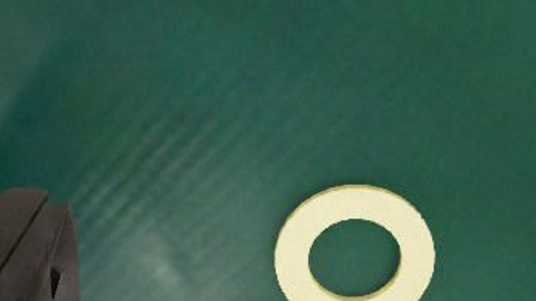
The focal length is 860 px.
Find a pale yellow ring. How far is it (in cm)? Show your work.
Location: (340, 208)
Endpoints: (276, 256), (433, 256)
Apparent size = 433 − 276 = 157 px
True size ≈ 2.3 cm
Depth = focal length × true size / apparent size = 860 × 2.3 / 157 = 12.6 cm
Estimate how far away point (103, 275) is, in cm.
12.9
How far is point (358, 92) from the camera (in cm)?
11.9
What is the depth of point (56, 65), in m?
0.118
